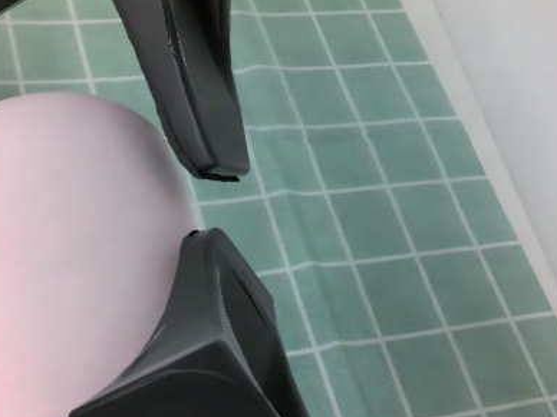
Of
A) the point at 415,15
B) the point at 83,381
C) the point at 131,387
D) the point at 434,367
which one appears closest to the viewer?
the point at 131,387

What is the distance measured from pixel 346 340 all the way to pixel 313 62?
0.197 m

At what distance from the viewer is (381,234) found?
546 mm

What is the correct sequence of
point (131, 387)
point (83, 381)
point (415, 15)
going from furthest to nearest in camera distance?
1. point (415, 15)
2. point (83, 381)
3. point (131, 387)

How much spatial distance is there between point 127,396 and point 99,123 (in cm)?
9.2

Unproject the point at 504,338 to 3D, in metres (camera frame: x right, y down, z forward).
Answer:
(0.120, 0.070, 0.525)

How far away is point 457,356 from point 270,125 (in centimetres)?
16.8

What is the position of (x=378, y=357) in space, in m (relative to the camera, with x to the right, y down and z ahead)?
(0.051, 0.076, 0.498)

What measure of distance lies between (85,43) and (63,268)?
16.60 inches

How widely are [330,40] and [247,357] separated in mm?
479

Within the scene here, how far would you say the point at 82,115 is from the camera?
203mm

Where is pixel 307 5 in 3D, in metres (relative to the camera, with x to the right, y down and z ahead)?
(0.019, -0.133, 0.644)

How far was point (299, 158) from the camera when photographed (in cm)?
56.2

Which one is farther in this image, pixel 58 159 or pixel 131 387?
pixel 58 159

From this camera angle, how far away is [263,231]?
0.525 meters

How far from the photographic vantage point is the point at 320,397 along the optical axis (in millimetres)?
476

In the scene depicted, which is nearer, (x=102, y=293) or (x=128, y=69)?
(x=102, y=293)

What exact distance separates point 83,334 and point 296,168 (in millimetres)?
396

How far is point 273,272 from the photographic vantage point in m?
0.512

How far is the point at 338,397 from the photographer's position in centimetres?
47.8

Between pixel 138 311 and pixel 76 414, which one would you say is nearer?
pixel 76 414

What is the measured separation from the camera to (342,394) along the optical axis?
47.9 centimetres

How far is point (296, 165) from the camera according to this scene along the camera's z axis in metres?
0.558
